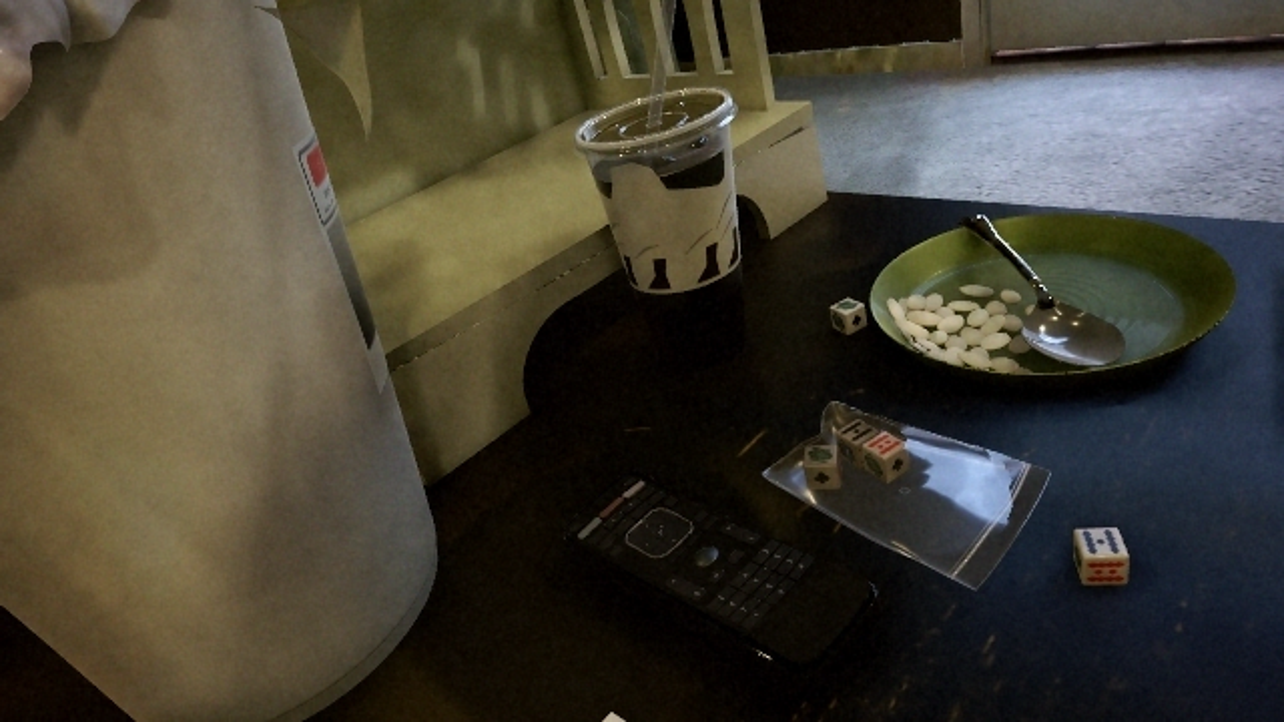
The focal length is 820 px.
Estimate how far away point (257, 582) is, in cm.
32.3
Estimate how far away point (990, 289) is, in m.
0.507
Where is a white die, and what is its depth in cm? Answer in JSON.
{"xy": [1100, 550], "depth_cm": 31.1}
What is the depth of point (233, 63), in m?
0.283
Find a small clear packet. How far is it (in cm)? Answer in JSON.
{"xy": [951, 502], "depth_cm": 35.5}
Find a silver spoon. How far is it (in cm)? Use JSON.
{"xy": [1076, 325], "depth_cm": 44.3}
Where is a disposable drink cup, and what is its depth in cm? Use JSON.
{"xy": [685, 273], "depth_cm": 48.1}
